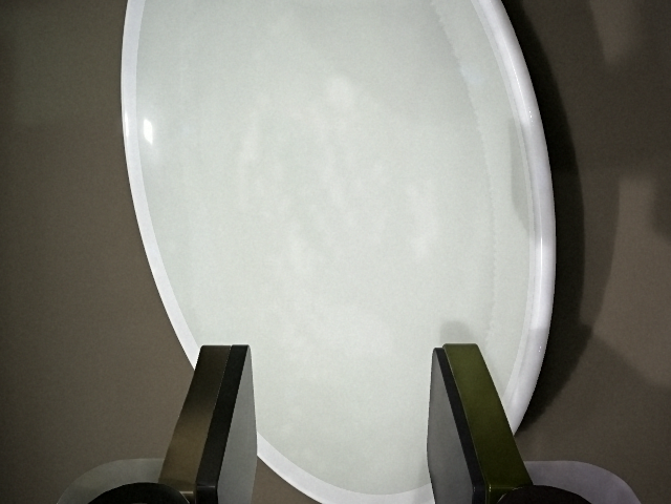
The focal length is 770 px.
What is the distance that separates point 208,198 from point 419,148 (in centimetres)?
11.6

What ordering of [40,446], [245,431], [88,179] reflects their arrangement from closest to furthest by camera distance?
[245,431] → [88,179] → [40,446]

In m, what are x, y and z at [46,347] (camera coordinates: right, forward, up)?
(-0.213, 0.566, -0.070)

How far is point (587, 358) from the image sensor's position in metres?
0.19

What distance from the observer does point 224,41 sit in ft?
0.87

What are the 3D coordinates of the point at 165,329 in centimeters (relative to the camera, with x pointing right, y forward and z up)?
(-8.6, 38.7, -3.9)

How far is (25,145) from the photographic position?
0.50m

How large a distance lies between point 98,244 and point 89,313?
2.34 inches

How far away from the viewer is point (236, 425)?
10.1 cm

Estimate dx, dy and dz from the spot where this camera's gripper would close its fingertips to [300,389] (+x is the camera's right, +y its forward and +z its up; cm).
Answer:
(-1.4, 15.0, -2.6)

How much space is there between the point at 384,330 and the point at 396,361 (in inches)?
0.42

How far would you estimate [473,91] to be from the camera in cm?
18.0

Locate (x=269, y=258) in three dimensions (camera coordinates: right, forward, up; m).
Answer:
(-0.024, 0.281, -0.002)

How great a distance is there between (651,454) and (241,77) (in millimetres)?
175

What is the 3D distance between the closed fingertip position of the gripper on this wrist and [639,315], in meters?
0.09

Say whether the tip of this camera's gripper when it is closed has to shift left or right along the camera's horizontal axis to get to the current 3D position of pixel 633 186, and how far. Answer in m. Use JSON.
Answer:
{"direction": "right", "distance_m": 0.064}

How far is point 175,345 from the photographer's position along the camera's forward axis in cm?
38.2

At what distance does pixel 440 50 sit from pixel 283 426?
0.15 m

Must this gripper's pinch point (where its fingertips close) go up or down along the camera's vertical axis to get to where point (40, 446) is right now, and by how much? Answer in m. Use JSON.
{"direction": "down", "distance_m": 0.142}

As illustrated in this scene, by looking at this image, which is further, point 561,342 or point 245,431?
point 561,342

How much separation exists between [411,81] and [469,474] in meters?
0.14

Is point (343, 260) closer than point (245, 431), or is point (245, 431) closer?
point (245, 431)

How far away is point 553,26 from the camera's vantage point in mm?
175

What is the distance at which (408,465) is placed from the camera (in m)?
0.22

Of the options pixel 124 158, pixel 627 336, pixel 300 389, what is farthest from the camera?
pixel 124 158

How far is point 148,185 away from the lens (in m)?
0.31

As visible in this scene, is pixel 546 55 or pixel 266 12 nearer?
pixel 546 55
